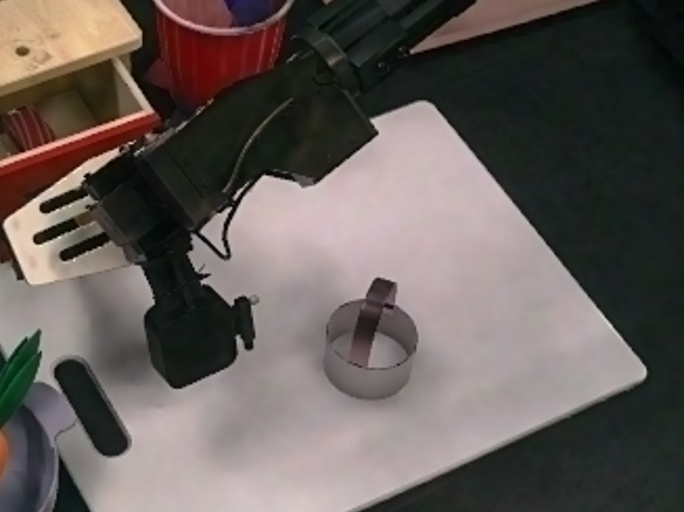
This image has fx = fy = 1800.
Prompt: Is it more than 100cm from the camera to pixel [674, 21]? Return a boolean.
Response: true

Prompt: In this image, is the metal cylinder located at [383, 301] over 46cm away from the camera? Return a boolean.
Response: true

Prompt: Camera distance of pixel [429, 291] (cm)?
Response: 118cm

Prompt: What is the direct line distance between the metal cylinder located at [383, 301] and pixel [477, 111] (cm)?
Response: 27cm

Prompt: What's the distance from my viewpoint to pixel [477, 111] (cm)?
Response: 129cm

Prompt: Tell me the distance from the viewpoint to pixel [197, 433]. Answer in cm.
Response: 109cm

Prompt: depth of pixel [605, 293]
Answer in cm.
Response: 119cm

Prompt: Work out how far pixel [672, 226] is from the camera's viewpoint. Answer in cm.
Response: 124cm

